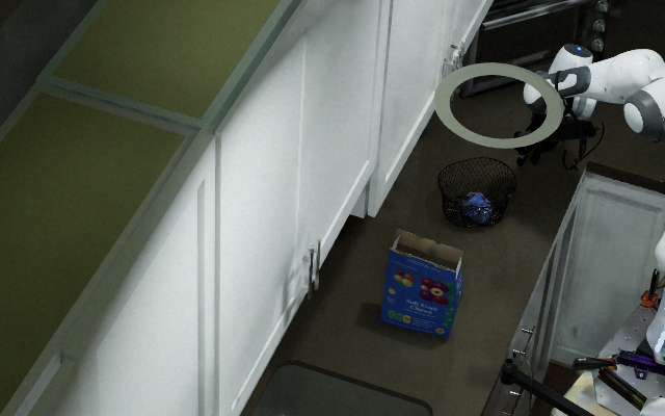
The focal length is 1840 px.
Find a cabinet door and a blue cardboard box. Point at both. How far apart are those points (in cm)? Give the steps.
Cabinet door: at (407, 102), depth: about 401.7 cm
Blue cardboard box: at (409, 301), depth: about 430.8 cm
Gap across the image: about 44.8 cm
Depth gap = 430.8 - 401.7 = 29.1 cm
Straight-line distance = sqrt(gap across the image^2 + depth gap^2) = sqrt(44.8^2 + 29.1^2) = 53.4 cm
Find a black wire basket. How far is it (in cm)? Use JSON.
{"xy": [453, 203], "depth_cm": 455.6}
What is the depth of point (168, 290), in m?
2.832
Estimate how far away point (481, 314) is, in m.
4.423
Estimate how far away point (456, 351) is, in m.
4.335
